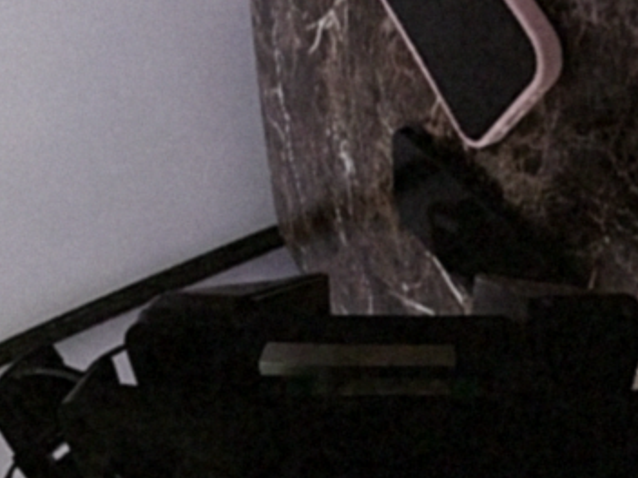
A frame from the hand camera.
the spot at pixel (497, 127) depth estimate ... 19 centimetres.
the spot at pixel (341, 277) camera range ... 58 centimetres.
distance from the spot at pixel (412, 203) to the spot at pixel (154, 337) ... 23 centimetres.
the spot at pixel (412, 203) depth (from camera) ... 30 centimetres.
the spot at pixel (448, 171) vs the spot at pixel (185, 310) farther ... The spot at pixel (448, 171).
